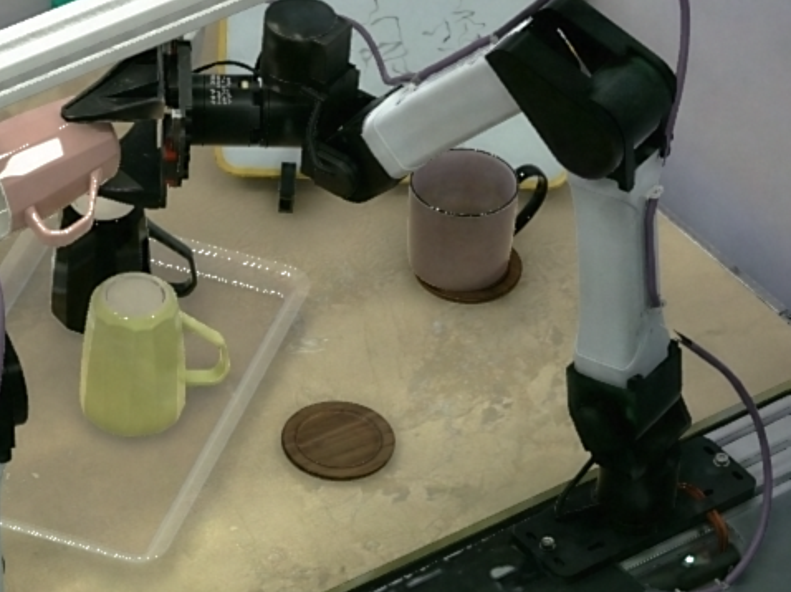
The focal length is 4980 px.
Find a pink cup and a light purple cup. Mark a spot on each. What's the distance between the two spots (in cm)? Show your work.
Pink cup: pixel (32, 143), depth ≈ 381.7 cm
Light purple cup: pixel (467, 248), depth ≈ 407.3 cm
Gap in the image plane ≈ 35.9 cm
Depth gap = 407.3 - 381.7 = 25.6 cm
Total distance = √(gap in the image plane² + depth gap²) = √(35.9² + 25.6²) = 44.1 cm
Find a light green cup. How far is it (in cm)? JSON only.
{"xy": [115, 367], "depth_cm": 392.8}
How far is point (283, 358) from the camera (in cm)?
405.1
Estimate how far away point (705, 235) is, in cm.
423.3
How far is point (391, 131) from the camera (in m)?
3.809
